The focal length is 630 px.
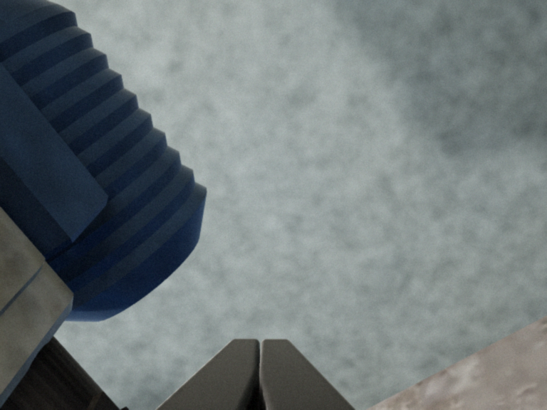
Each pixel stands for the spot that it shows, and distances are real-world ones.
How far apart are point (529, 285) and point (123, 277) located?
1.109 meters

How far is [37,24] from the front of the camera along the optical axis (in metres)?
0.448

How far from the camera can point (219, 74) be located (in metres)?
1.214

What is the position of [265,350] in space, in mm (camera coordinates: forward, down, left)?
(87, 20, 1)

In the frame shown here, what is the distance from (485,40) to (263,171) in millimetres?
492

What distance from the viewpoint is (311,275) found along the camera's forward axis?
1.356m

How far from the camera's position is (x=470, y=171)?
126.7 centimetres

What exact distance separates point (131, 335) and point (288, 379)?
1.407 metres

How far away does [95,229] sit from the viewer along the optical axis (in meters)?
0.456

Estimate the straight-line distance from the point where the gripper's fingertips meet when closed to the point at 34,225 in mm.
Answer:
328

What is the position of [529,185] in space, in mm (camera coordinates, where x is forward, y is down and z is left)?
(1273, -40, -519)

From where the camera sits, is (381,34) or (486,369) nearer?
(381,34)

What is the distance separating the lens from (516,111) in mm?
1223

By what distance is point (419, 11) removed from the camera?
3.822 ft

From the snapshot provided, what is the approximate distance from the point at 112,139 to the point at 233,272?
91.1 centimetres

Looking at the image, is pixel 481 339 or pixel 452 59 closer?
pixel 452 59

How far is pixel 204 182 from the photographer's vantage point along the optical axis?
4.233ft

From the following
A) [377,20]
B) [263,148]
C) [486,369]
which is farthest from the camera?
[486,369]

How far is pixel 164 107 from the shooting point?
1.239 m

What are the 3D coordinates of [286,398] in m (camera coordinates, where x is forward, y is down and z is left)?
(0.072, 0.022, -0.002)

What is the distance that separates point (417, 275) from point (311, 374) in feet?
4.306

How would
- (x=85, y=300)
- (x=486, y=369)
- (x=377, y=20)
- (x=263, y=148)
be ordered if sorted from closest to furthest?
1. (x=85, y=300)
2. (x=377, y=20)
3. (x=263, y=148)
4. (x=486, y=369)

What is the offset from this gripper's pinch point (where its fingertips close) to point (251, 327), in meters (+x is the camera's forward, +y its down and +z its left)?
(1.307, 0.249, 0.048)

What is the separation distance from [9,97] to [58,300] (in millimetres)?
142

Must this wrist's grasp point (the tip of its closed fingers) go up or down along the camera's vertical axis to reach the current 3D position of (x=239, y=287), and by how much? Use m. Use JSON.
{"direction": "down", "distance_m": 0.154}

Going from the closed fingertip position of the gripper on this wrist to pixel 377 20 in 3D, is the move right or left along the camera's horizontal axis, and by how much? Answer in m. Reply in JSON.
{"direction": "right", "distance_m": 0.197}
